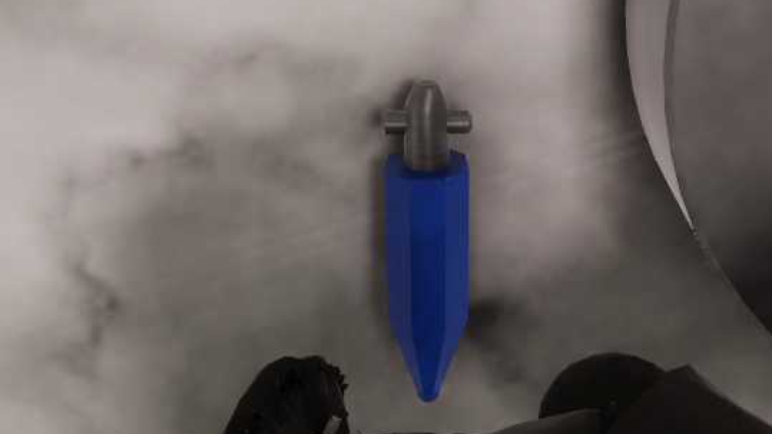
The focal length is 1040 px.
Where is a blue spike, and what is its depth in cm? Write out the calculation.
Pixel: (431, 168)
Opposite edges: (386, 241), (468, 241)
Size in pixels = 468 - 386 = 82 px
Physical size ≈ 1.3 cm
Distance = focal length × physical size / size in pixels = 1040 × 1.3 / 82 = 16.5 cm
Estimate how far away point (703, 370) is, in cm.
18.6
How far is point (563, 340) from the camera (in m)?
0.183
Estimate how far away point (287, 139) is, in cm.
17.0
